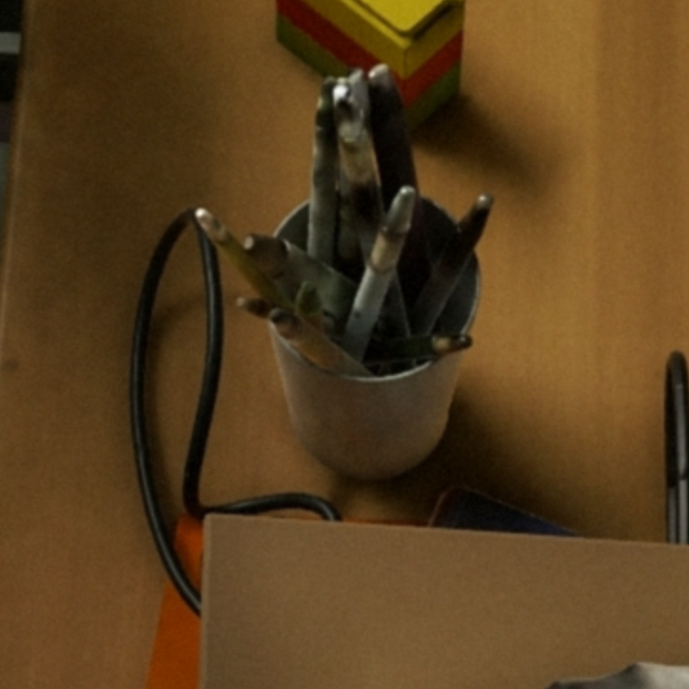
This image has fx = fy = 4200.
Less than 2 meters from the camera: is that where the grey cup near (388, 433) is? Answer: Yes
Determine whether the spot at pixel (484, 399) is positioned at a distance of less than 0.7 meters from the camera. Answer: No
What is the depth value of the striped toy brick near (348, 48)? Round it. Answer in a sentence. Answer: The striped toy brick near (348, 48) appears at a camera distance of 1.5 meters.
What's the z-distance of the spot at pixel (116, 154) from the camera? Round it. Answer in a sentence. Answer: The depth of the spot at pixel (116, 154) is 1.5 meters.
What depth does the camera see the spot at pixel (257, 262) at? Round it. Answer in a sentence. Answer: Looking through the camera, the spot at pixel (257, 262) is about 1.4 meters away.
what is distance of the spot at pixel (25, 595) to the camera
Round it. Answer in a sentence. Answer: From the lens, the spot at pixel (25, 595) is about 1.4 meters away.
